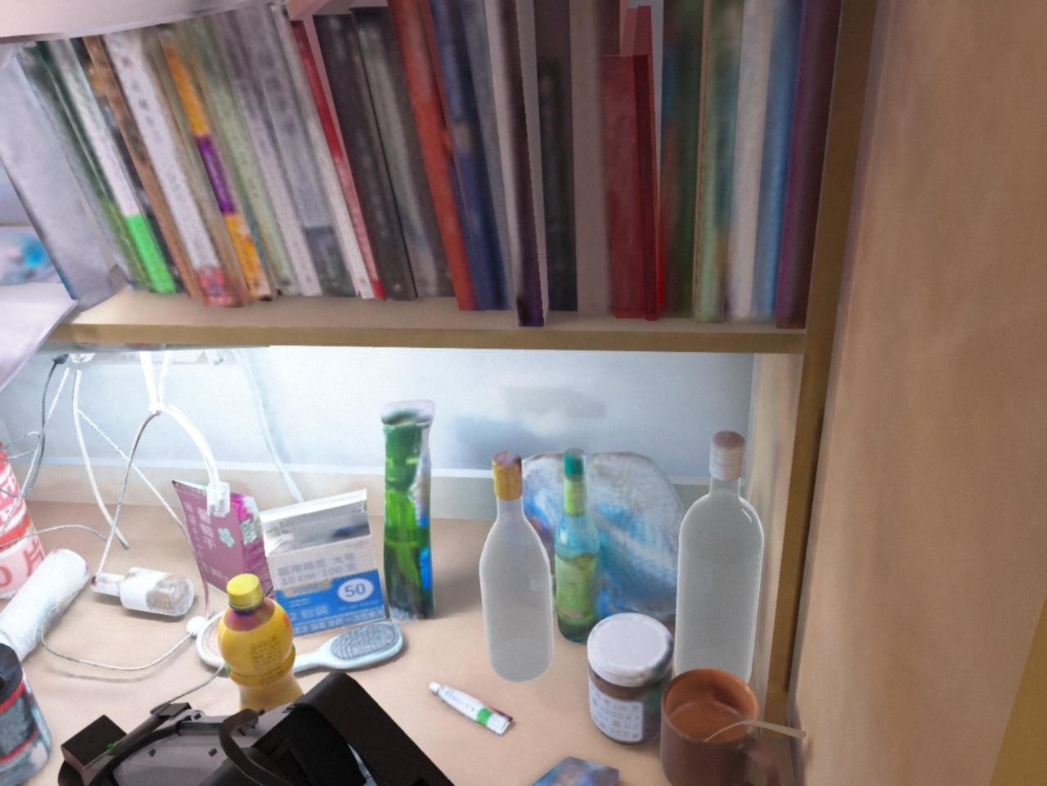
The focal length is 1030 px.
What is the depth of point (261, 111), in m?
0.799
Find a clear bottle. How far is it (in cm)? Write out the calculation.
Location: (515, 625)
Endpoints: (481, 591), (551, 587)
Span in pixels = sqrt((551 - 481)^2 + (591 - 587)^2) = 70 px
True span ≈ 7.3 cm
Distance from the camera = focal length * true span / span in pixels = 1030 * 7.3 / 70 = 107.4 cm
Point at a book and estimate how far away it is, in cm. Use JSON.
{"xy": [765, 267], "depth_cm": 77.7}
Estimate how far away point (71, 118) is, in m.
0.823
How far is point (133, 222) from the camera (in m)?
0.867
